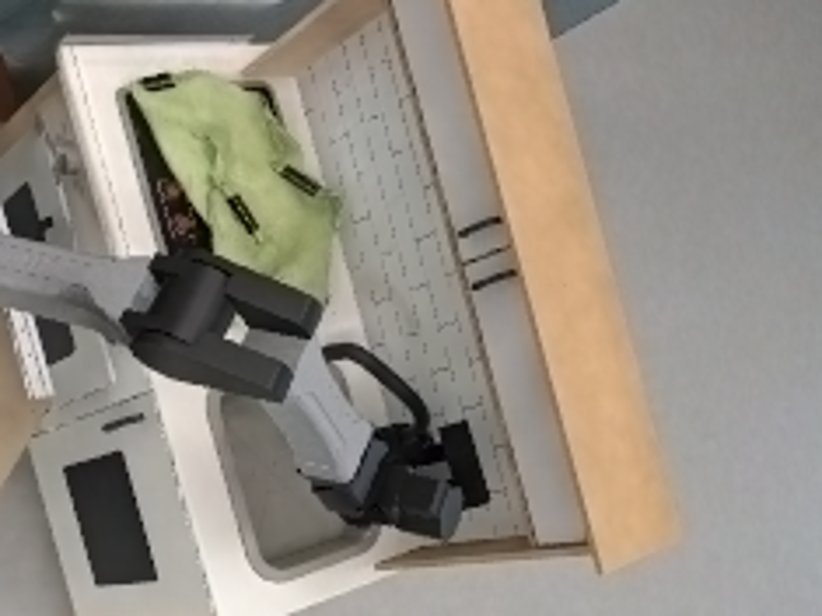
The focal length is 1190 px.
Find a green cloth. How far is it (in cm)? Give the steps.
Location: (211, 138)
Edge pixels: (160, 73), (328, 290)
Apparent span = sqrt((328 - 160)^2 + (290 - 73)^2) = 274 px
Physical span ≈ 30.4 cm
Depth = focal length * physical span / apparent span = 1190 * 30.4 / 274 = 132.0 cm
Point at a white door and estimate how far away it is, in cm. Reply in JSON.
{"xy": [141, 512], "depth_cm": 137.7}
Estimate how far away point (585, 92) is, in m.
2.55
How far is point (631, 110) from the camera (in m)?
2.63
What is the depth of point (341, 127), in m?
1.41
